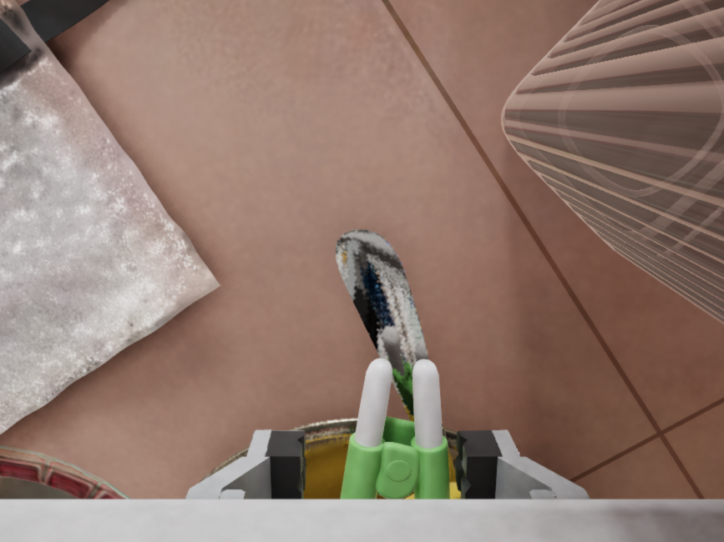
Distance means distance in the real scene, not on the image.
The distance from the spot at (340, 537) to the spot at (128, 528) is 4.2 centimetres.
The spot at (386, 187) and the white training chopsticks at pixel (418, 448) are 8.7 centimetres apart.
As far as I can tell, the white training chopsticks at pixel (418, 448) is 18.1 centimetres from the camera.
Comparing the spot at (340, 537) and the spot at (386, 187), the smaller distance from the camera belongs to the spot at (340, 537).
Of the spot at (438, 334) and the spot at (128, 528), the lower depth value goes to the spot at (128, 528).
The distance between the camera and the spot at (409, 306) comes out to 17.0 centimetres.
